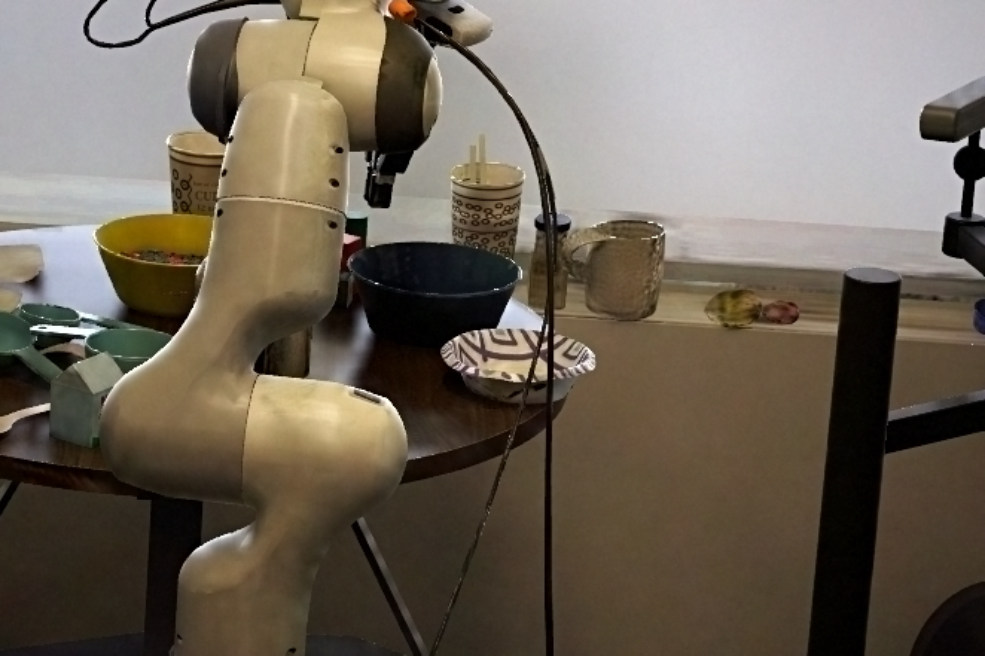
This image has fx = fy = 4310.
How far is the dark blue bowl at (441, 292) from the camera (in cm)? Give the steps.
Physical size ≈ 15.1 cm
Edges: (358, 294), (511, 294)
Size in pixels = 511 - 358 = 153 px
Depth = focal length * physical size / size in pixels = 4310 * 15.1 / 153 = 425.4 cm
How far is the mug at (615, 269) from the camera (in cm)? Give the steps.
Physical size ≈ 11.3 cm
Edges: (565, 269), (663, 269)
Size in pixels = 663 - 565 = 98 px
Depth = focal length * physical size / size in pixels = 4310 * 11.3 / 98 = 497.0 cm
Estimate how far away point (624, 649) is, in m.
5.115
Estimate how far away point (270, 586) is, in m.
3.565
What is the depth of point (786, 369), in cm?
500.5
